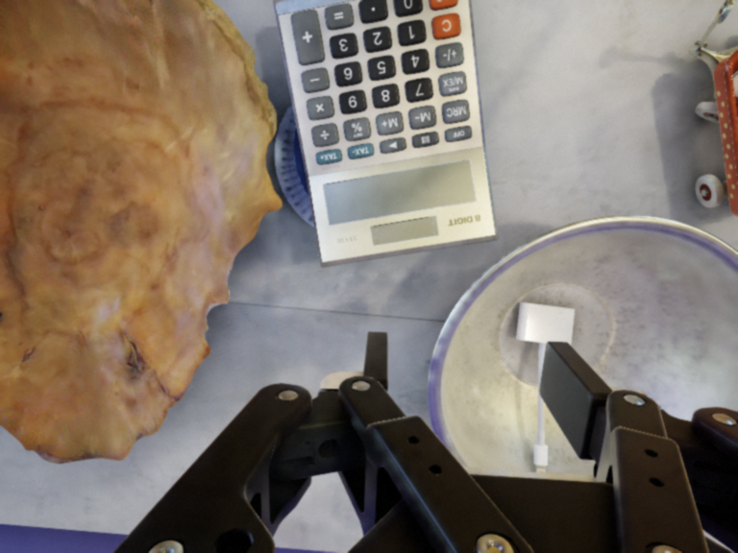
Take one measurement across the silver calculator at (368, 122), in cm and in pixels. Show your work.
Physical size ≈ 10.0 cm
Endpoints: (298, 134), (481, 105)
Size in pixels = sqrt((481 - 298)^2 + (134 - 105)^2) = 185 px
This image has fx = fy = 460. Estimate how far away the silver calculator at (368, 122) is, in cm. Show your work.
Depth = focal length * physical size / size in pixels = 460 * 10.0 / 185 = 24.9 cm
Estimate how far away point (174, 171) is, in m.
0.296
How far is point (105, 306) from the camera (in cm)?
31.3
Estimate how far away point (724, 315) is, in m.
0.273
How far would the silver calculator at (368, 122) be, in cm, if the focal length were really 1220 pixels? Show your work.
Depth = focal length * physical size / size in pixels = 1220 * 10.0 / 185 = 65.9 cm
